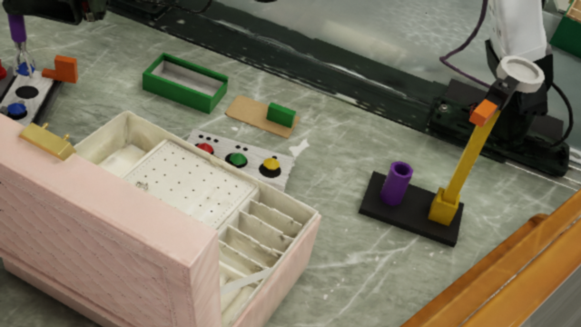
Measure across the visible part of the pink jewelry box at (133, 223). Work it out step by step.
Real size: about 19.1 cm
Edges: (81, 314), (182, 139)
Size in the image = sqrt((182 - 81)^2 + (314 - 139)^2) = 202 px
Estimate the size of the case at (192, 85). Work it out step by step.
Real size: about 9.7 cm
Edges: (147, 68), (222, 97)
Size in the image = sqrt((222 - 147)^2 + (97 - 68)^2) = 80 px
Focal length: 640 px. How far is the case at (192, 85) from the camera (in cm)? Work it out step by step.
Depth = focal length * real size / size in the image = 640 * 9.7 / 80 = 77.6 cm
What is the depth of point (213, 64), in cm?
87.1
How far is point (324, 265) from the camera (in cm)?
67.9
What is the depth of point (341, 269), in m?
0.681
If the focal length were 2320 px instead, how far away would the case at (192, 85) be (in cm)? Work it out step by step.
Depth = focal length * real size / size in the image = 2320 * 9.7 / 80 = 281.3 cm
